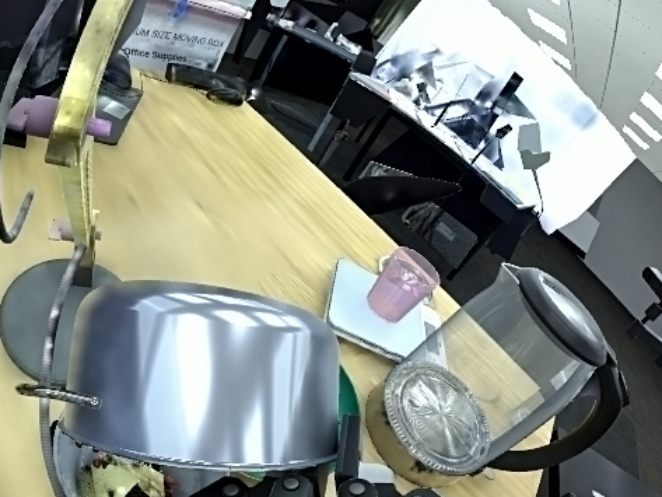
Compared with the jaws, is the pink translucent cup near (x=393, y=294) on the left or the right? Right.
Please report the left/right offset of the pale yellow chunk near (x=151, y=486) from the gripper. Left by 145 mm.
In the end effector frame, what up/down move lines me up with the pale yellow chunk near (x=151, y=486)? Down by 99 mm.
In this picture, the kettle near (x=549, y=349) is left of the gripper or right? Right.
How far is the pale yellow chunk near (x=151, y=486) beyond where the jaws currently end, along the gripper axis? Around 31 mm.
